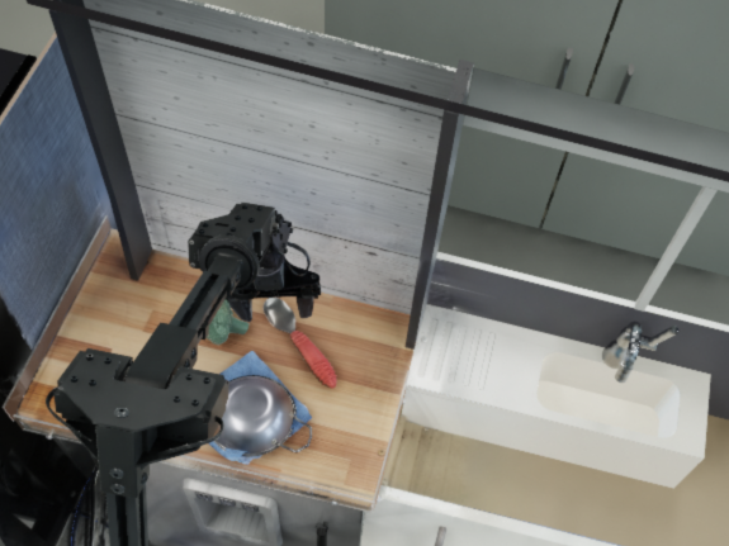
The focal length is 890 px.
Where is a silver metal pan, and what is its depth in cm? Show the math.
Position in the image: (249, 419)
Endpoints: (258, 455), (277, 382)
Apparent span = sqrt((277 - 258)**2 + (455 - 382)**2) = 75 px
Physical span ~ 8.3 cm
Distance from the camera = focal length * physical span / apparent span = 890 * 8.3 / 75 = 98.5 cm
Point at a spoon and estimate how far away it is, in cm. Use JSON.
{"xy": [275, 313], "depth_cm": 104.9}
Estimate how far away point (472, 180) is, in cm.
168.6
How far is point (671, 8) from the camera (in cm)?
127.9
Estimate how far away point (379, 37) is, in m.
1.44
